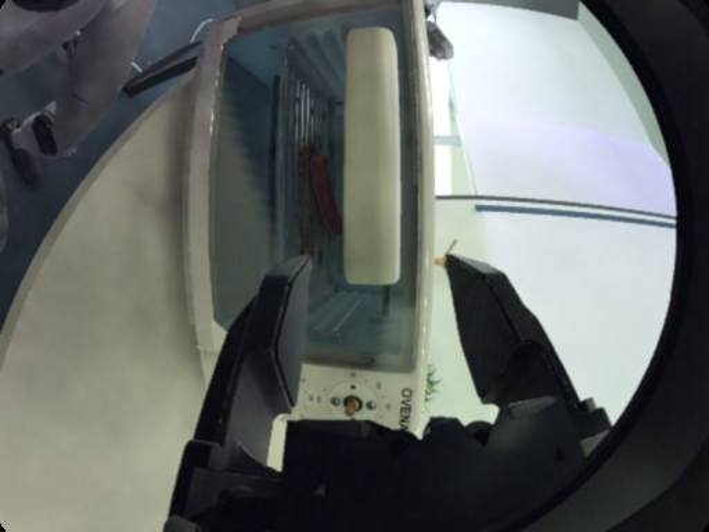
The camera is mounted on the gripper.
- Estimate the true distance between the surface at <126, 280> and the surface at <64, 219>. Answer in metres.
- 0.057 metres
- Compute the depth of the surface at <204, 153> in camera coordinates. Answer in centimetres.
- 16.8 centimetres
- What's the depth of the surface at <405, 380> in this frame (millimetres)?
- 167 millimetres
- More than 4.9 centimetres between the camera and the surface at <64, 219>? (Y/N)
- Y
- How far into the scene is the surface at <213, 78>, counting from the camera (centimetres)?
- 16.1 centimetres
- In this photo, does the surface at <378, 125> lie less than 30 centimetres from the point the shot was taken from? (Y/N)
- Y
